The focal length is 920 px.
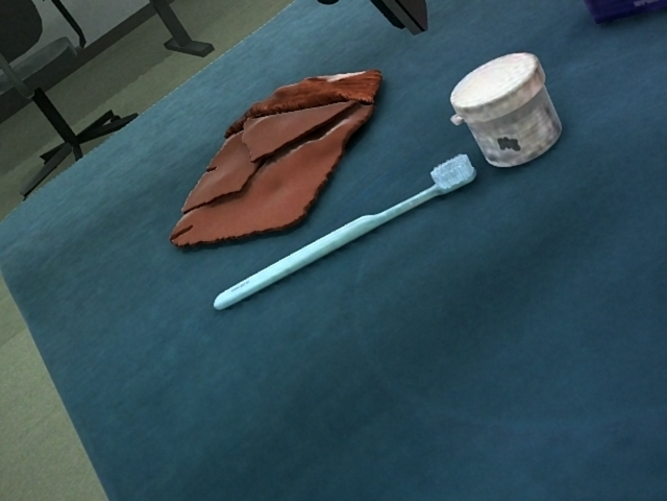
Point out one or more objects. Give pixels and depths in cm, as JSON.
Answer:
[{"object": "reddish-brown cloth", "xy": [306, 141], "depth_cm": 70.7}, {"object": "small off-white jar", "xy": [541, 122], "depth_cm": 52.4}, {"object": "toothbrush", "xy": [461, 171], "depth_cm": 54.2}]

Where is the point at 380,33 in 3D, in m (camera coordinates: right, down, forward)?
(0.044, -0.200, 0.849)

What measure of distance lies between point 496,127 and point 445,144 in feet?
0.282

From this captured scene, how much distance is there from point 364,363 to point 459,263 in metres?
0.077

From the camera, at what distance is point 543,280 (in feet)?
1.451

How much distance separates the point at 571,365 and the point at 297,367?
158mm

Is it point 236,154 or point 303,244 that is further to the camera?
point 236,154

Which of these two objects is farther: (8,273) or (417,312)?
(8,273)

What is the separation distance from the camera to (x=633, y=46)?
582 millimetres

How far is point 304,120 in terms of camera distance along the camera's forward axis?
71.7 centimetres

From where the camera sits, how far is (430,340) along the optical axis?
0.450 meters

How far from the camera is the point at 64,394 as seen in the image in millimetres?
605

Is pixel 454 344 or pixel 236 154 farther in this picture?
pixel 236 154

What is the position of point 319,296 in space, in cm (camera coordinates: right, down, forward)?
(-0.8, 2.7, 53.6)

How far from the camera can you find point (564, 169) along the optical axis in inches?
20.07

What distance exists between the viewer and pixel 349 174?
645mm

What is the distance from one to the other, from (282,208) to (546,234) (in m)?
0.222

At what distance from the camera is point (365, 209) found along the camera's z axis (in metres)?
0.593
